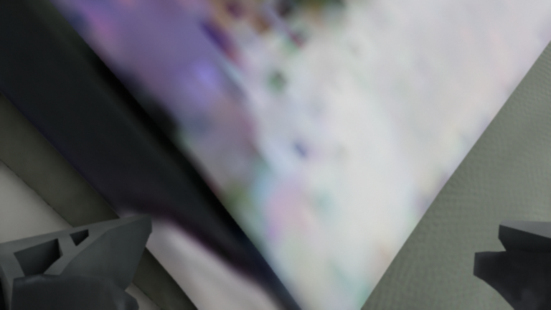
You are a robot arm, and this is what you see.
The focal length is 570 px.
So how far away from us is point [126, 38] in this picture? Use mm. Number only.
118
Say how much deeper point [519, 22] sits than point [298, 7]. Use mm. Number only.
32
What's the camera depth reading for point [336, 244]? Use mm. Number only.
131
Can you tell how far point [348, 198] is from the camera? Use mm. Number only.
138
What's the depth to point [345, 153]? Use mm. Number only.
142
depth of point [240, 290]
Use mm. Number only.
140
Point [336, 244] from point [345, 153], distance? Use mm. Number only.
24
